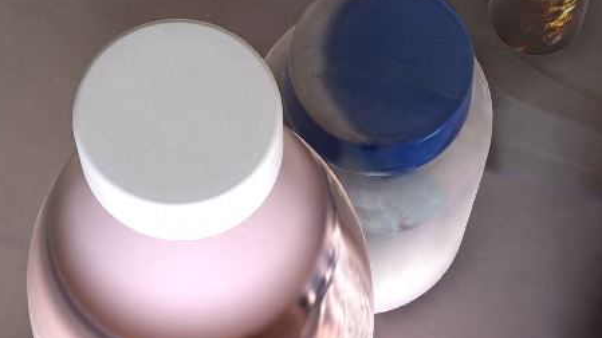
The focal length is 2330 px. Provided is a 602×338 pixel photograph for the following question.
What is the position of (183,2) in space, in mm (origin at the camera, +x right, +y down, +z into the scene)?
(-30, -43, 602)

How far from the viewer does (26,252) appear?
0.574 m

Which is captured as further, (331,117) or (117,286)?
(331,117)

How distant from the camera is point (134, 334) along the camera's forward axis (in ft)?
1.146

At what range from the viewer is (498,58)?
599mm

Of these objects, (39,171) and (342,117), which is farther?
(39,171)

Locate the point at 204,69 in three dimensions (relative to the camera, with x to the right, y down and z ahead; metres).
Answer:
(-0.013, -0.014, 0.320)

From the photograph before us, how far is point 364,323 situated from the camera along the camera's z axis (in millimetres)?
383

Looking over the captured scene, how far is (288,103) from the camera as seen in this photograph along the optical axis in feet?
1.660

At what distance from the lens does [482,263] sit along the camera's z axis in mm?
577

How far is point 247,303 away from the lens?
344 millimetres

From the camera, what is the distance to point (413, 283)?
1.832 feet

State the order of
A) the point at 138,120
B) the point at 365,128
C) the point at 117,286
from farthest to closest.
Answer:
the point at 365,128, the point at 117,286, the point at 138,120

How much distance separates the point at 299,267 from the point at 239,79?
4.1 centimetres

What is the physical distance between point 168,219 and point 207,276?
0.023 m

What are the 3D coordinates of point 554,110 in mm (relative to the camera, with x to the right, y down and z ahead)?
(64, -15, 594)

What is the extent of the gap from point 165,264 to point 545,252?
258mm

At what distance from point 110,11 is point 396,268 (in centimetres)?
11.2

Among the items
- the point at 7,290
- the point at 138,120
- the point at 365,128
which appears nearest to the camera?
the point at 138,120

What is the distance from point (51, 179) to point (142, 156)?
0.270m

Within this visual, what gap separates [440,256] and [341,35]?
7.7 cm

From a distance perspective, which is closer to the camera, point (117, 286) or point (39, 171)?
point (117, 286)

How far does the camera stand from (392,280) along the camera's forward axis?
55.0 centimetres
